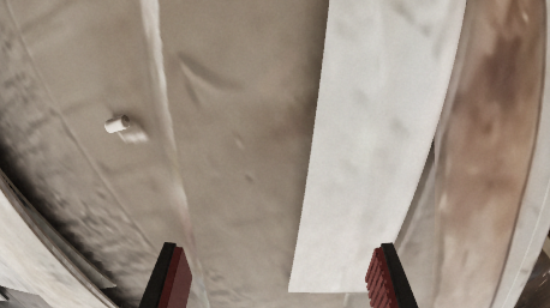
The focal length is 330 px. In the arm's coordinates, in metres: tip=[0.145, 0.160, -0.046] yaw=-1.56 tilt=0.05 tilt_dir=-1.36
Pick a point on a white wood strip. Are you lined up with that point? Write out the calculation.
White wood strip: at (362, 83)
Spot straight below the gripper: (275, 198)
Error right in the picture ~ 0.032 m
Error up in the picture ~ 0.064 m
Picture right, in the arm's axes = (cos(yaw), sin(yaw)) = (cos(-1.56), sin(-1.56)) = (0.011, -1.000)
Picture up, in the arm's axes = (-sin(yaw), cos(yaw)) = (1.000, 0.011)
Move = error right * picture right + error up * picture up = 0.032 * (0.011, -1.000) + 0.064 * (1.000, 0.011) = (0.064, -0.031) m
Goal = tip + move = (0.145, 0.160) + (0.064, -0.031) = (0.209, 0.129) m
Distance to move = sqrt(0.064**2 + (-0.031)**2) = 0.071 m
Lined up (within 0.02 m)? 0.071 >= 0.02, so no
